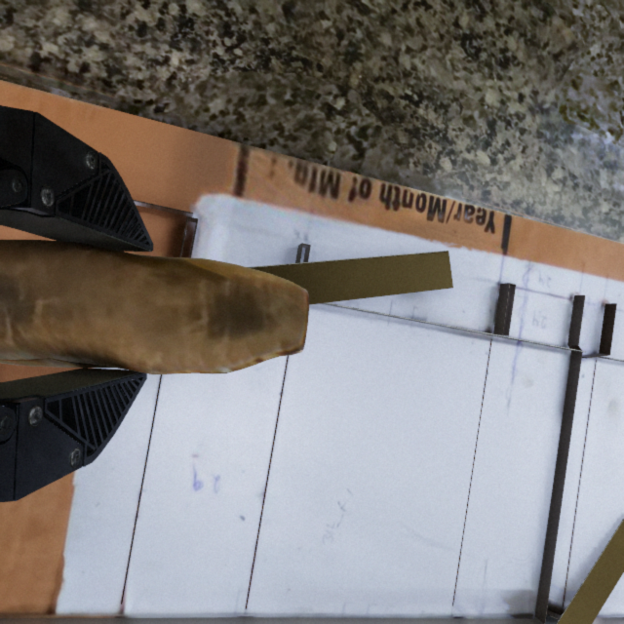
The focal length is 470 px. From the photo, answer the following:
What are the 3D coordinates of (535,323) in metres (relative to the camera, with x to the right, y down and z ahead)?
(0.150, 0.008, 0.317)

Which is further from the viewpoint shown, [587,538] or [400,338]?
[587,538]

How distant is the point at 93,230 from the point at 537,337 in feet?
0.924

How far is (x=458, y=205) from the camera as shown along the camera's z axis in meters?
0.301

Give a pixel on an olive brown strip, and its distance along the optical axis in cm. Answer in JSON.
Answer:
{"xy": [337, 273], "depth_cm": 27.1}

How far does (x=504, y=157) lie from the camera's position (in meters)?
0.328

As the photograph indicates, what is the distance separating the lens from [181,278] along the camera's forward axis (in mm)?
181

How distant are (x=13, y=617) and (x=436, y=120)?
371mm

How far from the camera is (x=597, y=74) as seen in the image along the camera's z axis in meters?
0.350

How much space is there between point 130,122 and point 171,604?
0.849 ft

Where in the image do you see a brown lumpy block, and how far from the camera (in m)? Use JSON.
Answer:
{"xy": [65, 280], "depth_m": 0.163}

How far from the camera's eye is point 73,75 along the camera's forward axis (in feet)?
0.839

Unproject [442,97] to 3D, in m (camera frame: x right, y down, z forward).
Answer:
(0.087, -0.143, 0.315)

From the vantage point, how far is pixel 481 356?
305mm

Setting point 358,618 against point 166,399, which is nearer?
point 166,399

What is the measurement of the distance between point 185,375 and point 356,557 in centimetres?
14.9

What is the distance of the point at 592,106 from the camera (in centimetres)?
34.9

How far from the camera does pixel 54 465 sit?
130 millimetres

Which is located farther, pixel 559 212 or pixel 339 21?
pixel 559 212
